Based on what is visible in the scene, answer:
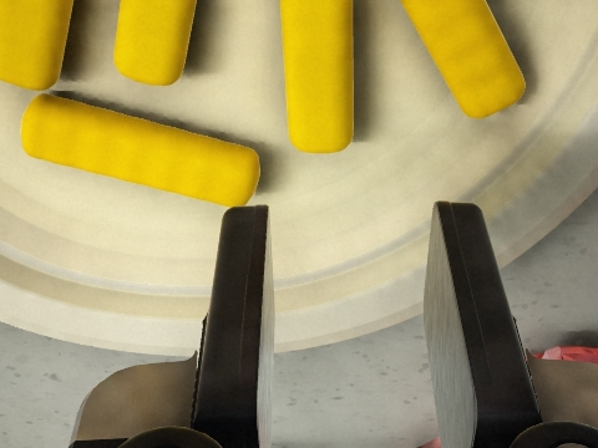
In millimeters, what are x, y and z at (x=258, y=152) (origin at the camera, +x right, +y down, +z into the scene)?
(-8, -15, 157)

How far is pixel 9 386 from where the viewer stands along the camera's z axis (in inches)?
7.91

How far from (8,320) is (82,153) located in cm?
4.5

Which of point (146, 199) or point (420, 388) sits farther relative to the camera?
point (420, 388)

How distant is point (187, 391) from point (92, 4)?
8.6cm

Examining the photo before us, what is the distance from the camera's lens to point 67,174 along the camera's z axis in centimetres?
16.1

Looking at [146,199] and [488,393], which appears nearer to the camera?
[488,393]

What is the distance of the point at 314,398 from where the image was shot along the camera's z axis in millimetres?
202

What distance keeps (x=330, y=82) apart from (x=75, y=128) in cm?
4.8

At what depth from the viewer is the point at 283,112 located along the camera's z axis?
0.15 m

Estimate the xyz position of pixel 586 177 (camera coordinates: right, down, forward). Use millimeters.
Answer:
(54, -9, 142)

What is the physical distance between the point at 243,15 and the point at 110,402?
8.3 cm

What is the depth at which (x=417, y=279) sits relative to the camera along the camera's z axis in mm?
157

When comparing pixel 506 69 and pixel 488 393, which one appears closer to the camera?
pixel 488 393

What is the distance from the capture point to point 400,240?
0.16m

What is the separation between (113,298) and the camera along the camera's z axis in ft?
0.55

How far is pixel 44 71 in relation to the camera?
0.450 ft
